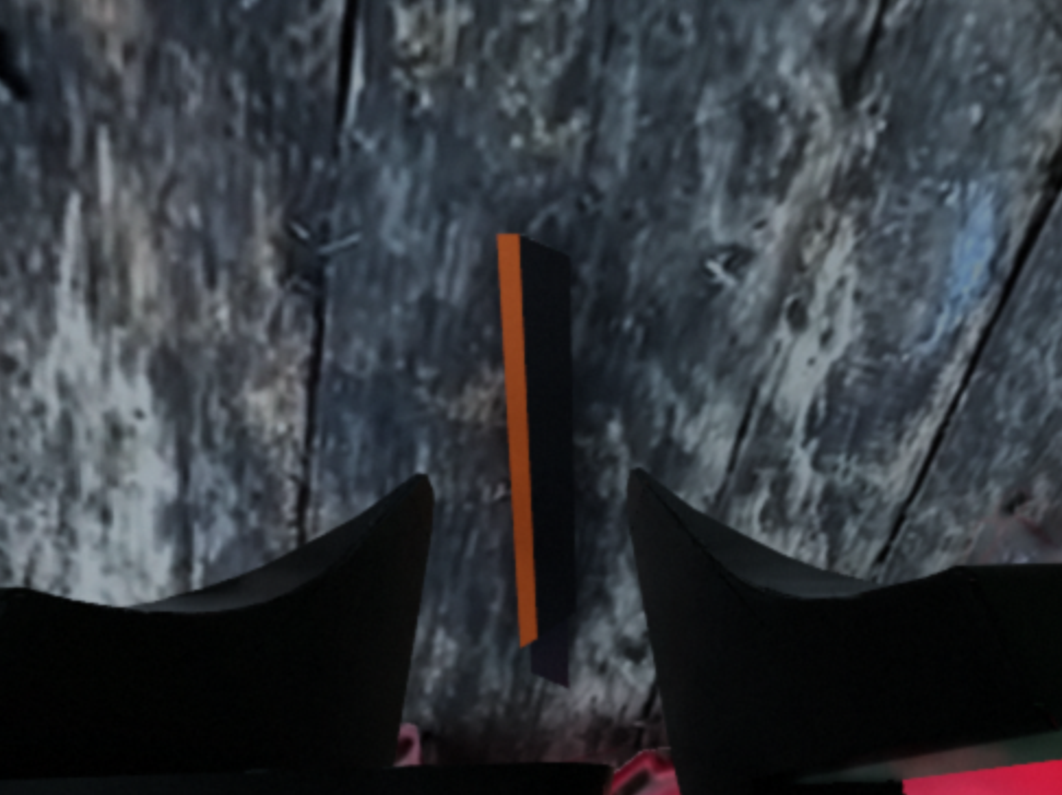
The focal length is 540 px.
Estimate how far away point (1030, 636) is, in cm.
3.3
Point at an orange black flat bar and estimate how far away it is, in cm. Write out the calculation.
Pixel: (534, 501)
Endpoints: (532, 238), (557, 683)
Size in the image = sqrt((557 - 532)**2 + (683 - 238)**2) = 446 px
True size ~ 15.1 cm
Depth = focal length * true size / size in the image = 540 * 15.1 / 446 = 18.3 cm
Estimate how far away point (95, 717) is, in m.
0.042
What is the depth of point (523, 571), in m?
0.180
